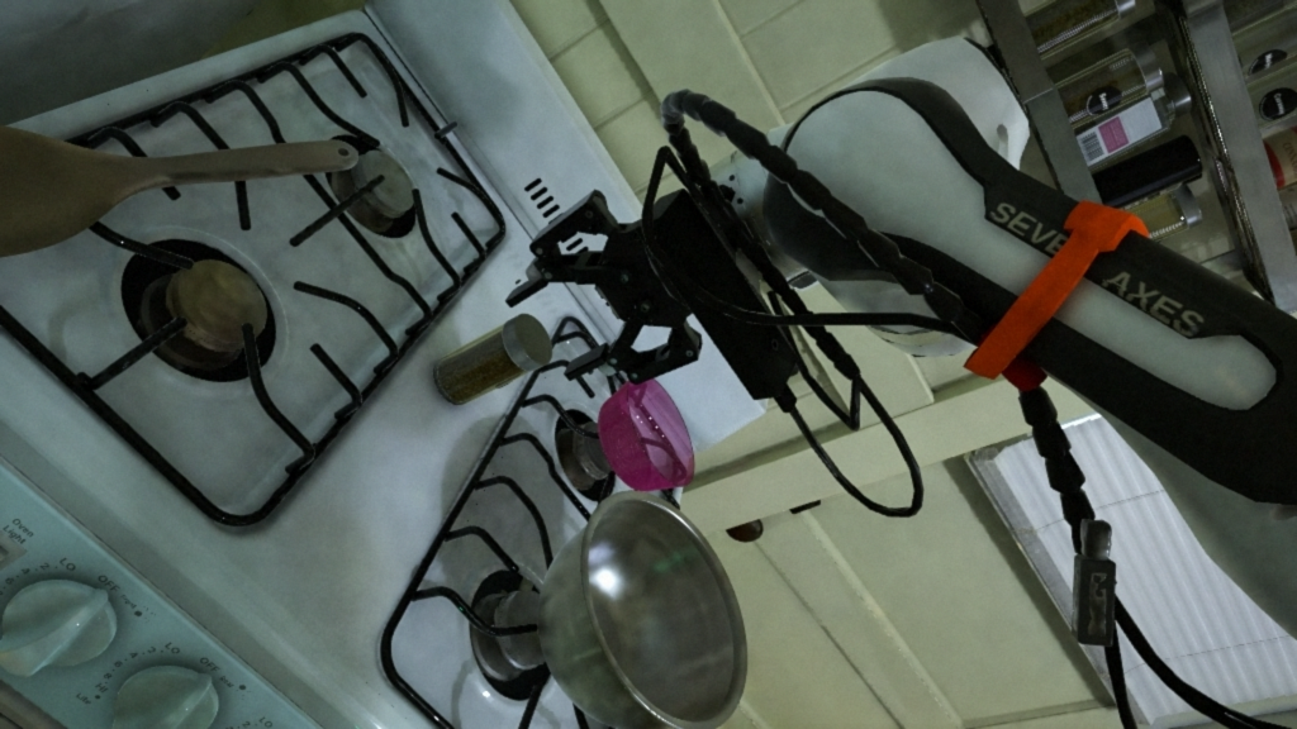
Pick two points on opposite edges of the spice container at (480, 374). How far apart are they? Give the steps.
Physical span ≈ 4.2 cm
Endpoints: (465, 344), (489, 392)
Span in pixels = sqrt((489 - 465)^2 + (392 - 344)^2) = 54 px
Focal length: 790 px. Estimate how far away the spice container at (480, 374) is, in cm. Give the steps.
Depth = focal length * physical span / span in pixels = 790 * 4.2 / 54 = 61.4 cm
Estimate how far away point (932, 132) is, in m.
0.34
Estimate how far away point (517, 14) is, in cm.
79.2
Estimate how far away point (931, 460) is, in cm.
100.5
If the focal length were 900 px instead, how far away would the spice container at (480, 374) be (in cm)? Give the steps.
Depth = focal length * physical span / span in pixels = 900 * 4.2 / 54 = 70.0 cm
